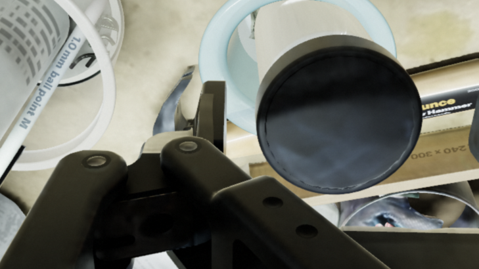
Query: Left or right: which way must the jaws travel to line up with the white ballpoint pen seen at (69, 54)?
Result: left
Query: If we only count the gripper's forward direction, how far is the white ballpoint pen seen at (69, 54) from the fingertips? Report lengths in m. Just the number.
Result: 0.106
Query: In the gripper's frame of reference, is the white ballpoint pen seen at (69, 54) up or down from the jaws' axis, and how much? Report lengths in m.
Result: down 0.025
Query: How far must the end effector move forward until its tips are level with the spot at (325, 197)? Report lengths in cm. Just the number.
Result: 10.3
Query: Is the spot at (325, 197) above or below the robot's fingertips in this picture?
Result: below
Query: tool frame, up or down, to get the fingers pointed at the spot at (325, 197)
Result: down
